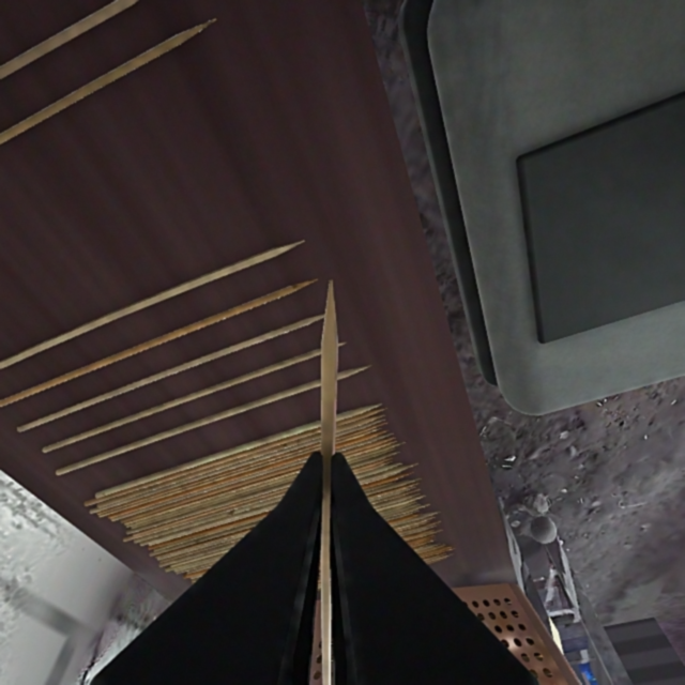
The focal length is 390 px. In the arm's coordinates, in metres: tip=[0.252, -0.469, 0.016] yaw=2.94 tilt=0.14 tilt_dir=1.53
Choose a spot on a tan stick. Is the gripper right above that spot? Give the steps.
Tan stick: at (81, 91)
Going straight down, the gripper lands at: (327, 299)
Gap right in the image ≈ -0.099 m
Gap up in the image ≈ 0.091 m
Image right, in the arm's axes = (cos(yaw), sin(yaw)) = (cos(2.94), sin(2.94)) = (-0.980, 0.200)
Image up, in the arm's axes = (-sin(yaw), cos(yaw)) = (-0.200, -0.980)
Move = gap right × image right + gap up × image up = -0.099 × (-0.980, 0.200) + 0.091 × (-0.200, -0.980) = (0.079, -0.109) m
Goal = tip + move = (0.252, -0.469) + (0.079, -0.109) = (0.331, -0.578) m
Distance to move = √(0.079² + (-0.109)²) = 0.135 m
Lined up (within 0.02 m)? 0.135 ≥ 0.02, so no
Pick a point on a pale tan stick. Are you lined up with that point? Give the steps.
Pale tan stick: at (28, 57)
Going straight down, the gripper lands at: (327, 299)
Gap right in the image ≈ -0.116 m
Gap up in the image ≈ 0.102 m
Image right, in the arm's axes = (cos(yaw), sin(yaw)) = (cos(2.94), sin(2.94)) = (-0.980, 0.200)
Image up, in the arm's axes = (-sin(yaw), cos(yaw)) = (-0.200, -0.980)
Move = gap right × image right + gap up × image up = -0.116 × (-0.980, 0.200) + 0.102 × (-0.200, -0.980) = (0.093, -0.123) m
Goal = tip + move = (0.252, -0.469) + (0.093, -0.123) = (0.345, -0.592) m
Distance to move = √(0.093² + (-0.123)²) = 0.154 m
Lined up (within 0.02 m)? 0.154 ≥ 0.02, so no
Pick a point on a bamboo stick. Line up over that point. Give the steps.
Bamboo stick: at (189, 426)
Going straight down, the gripper lands at: (327, 299)
Gap right in the image ≈ -0.089 m
Gap up in the image ≈ -0.091 m
Image right, in the arm's axes = (cos(yaw), sin(yaw)) = (cos(2.94), sin(2.94)) = (-0.980, 0.200)
Image up, in the arm's axes = (-sin(yaw), cos(yaw)) = (-0.200, -0.980)
Move = gap right × image right + gap up × image up = -0.089 × (-0.980, 0.200) + (-0.091) × (-0.200, -0.980) = (0.105, 0.071) m
Goal = tip + move = (0.252, -0.469) + (0.105, 0.071) = (0.357, -0.398) m
Distance to move = √(0.105² + 0.071²) = 0.127 m
Already lined up (within 0.02 m)? 0.127 ≥ 0.02, so no
